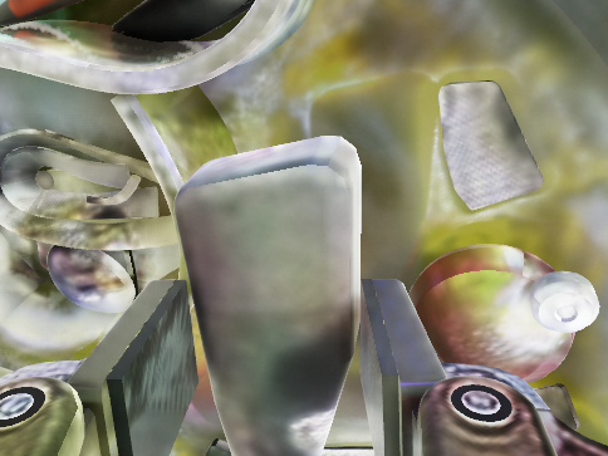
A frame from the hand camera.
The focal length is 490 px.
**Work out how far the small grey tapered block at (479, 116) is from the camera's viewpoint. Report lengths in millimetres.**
125 millimetres

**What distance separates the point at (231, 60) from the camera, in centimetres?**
9.3 centimetres

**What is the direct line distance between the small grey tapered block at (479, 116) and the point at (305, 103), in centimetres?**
4.6 centimetres

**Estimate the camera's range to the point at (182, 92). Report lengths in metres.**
0.133 metres

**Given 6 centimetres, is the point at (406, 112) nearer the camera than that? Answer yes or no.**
no

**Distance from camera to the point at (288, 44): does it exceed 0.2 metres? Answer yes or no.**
no

